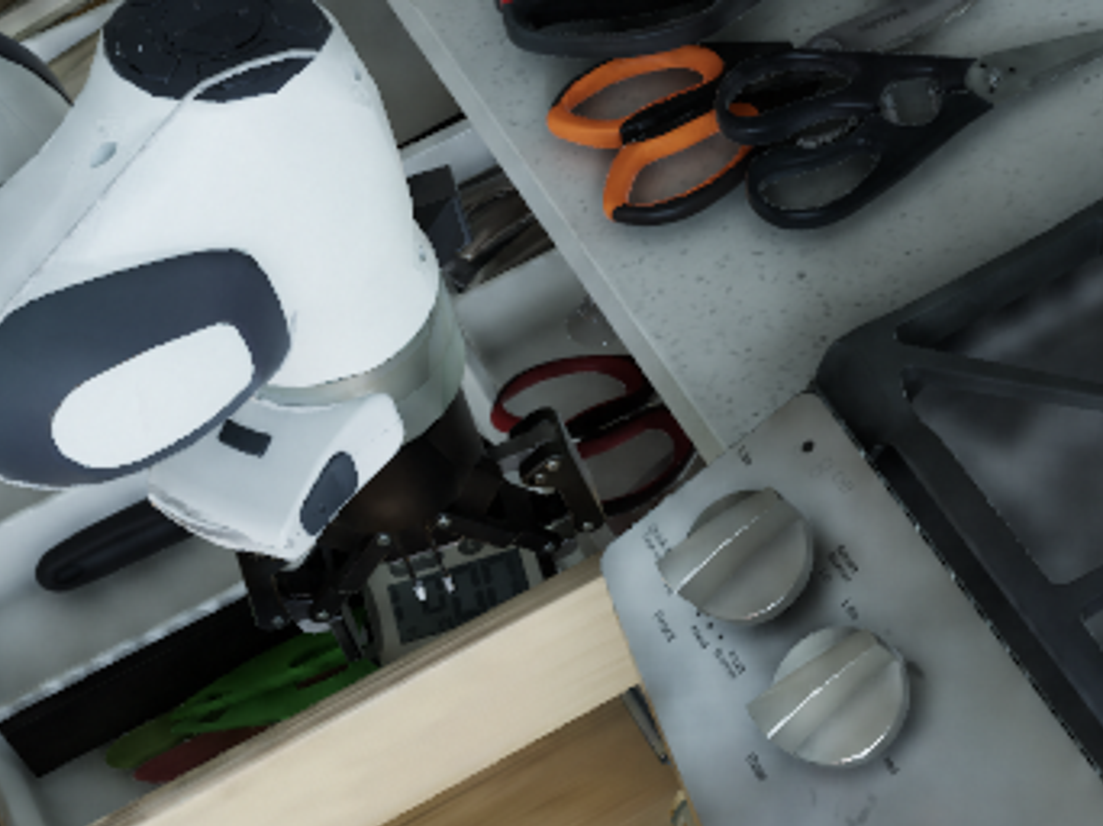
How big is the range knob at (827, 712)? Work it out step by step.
Real span: about 5.4 cm
Edge pixels: (793, 754), (885, 642)
Span in pixels = sqrt((885 - 793)^2 + (754 - 642)^2) = 145 px
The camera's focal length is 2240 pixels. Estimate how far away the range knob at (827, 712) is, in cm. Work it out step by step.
Depth = focal length * real span / span in pixels = 2240 * 5.4 / 145 = 83.4 cm
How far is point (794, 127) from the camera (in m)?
0.947
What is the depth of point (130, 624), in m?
1.055
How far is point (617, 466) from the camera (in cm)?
107.4
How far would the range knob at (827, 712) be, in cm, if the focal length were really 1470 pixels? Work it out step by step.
Depth = focal length * real span / span in pixels = 1470 * 5.4 / 145 = 54.7 cm
